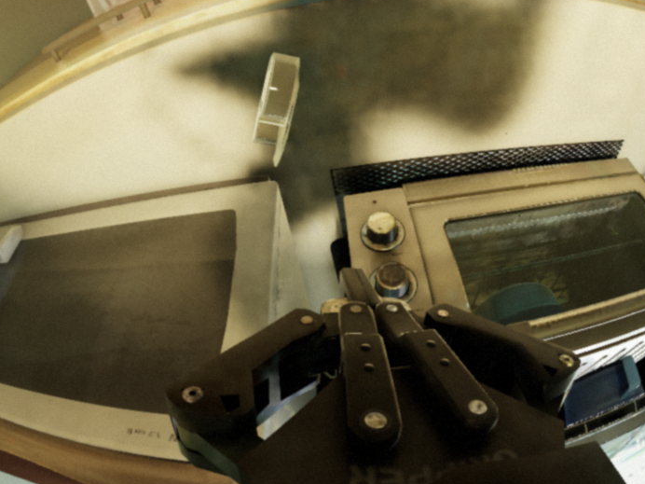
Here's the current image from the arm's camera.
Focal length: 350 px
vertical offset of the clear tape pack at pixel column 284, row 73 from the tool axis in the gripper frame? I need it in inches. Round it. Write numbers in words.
up: five inches
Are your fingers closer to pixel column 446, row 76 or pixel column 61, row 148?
pixel column 446, row 76
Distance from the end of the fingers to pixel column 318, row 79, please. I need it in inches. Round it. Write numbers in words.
nine inches
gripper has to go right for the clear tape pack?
nope
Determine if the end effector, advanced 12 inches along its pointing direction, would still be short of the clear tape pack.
nope
